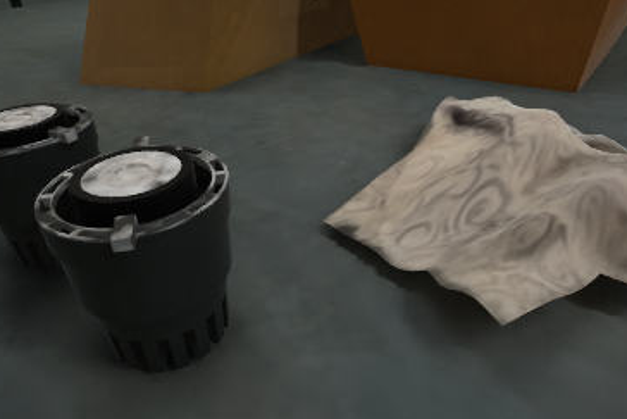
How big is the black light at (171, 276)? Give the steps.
Actual span: about 8.3 cm
Endpoints: (110, 152), (209, 352)
Span in the image = sqrt((209 - 110)^2 + (352 - 152)^2) = 223 px
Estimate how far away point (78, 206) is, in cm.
13.0
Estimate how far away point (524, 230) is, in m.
0.183
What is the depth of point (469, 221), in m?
0.208
